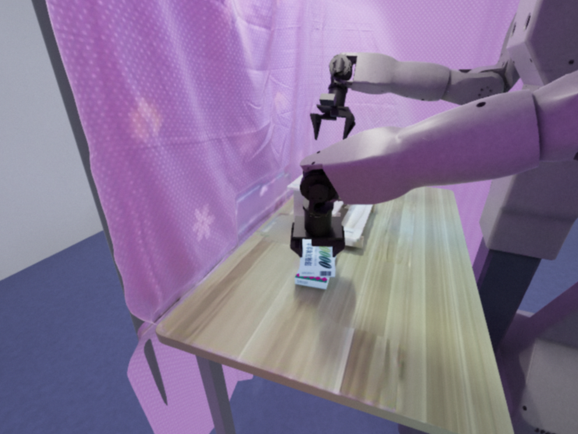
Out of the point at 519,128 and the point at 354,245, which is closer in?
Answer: point at 519,128
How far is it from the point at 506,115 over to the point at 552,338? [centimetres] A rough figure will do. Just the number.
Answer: 85
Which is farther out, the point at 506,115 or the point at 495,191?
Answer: point at 495,191
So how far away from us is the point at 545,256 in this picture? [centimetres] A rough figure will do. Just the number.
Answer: 65
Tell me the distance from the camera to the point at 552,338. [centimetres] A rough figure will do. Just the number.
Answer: 76
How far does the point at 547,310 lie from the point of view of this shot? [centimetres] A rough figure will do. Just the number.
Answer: 79
